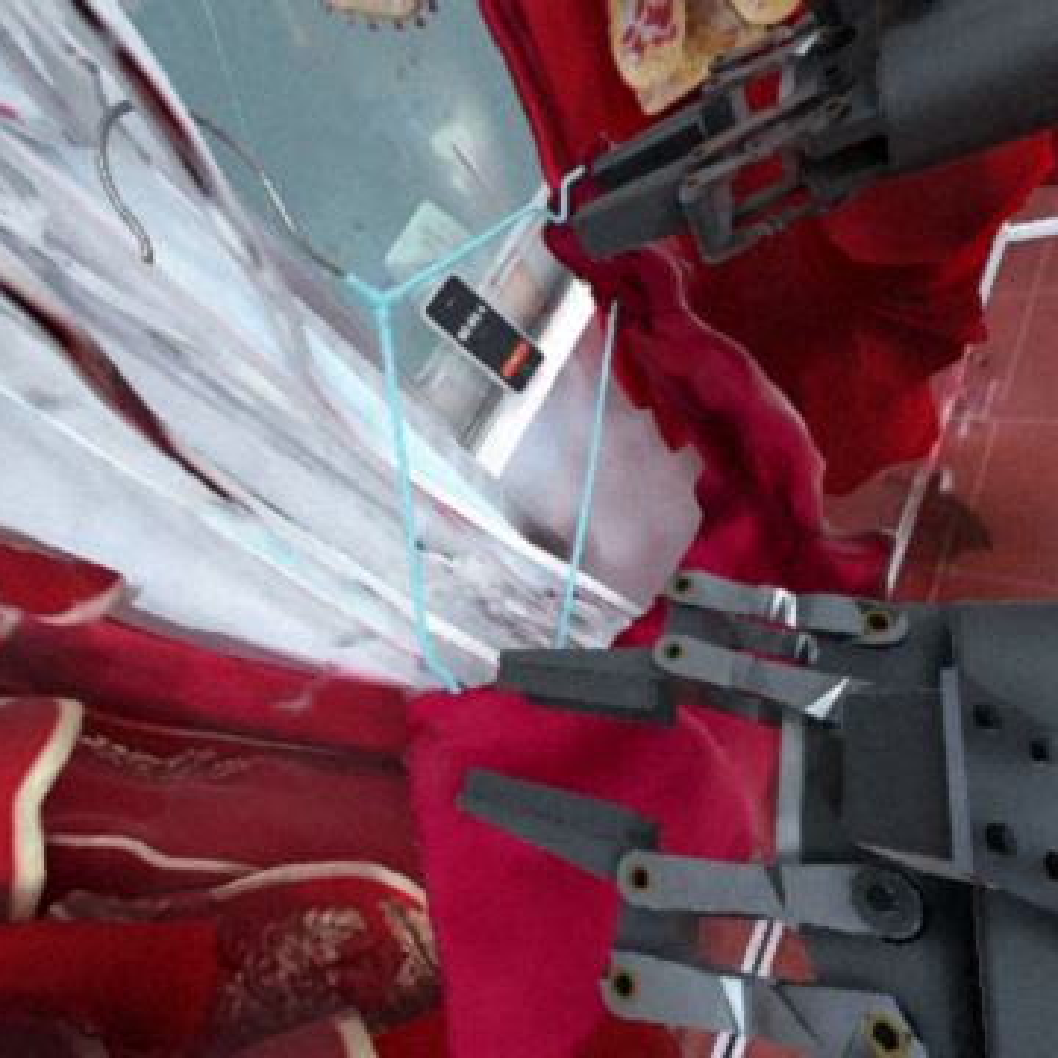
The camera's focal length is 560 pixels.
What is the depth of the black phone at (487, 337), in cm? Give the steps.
Actual size ≈ 16.9 cm
Opposite edges: (433, 291), (534, 378)
Size in pixels = √((534 - 433)² + (378 - 291)²) = 133 px
Depth = focal length · actual size / size in pixels = 560 · 16.9 / 133 = 71.2 cm
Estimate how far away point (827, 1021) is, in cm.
9.9
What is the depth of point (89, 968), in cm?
17.0
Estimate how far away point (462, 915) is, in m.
0.18
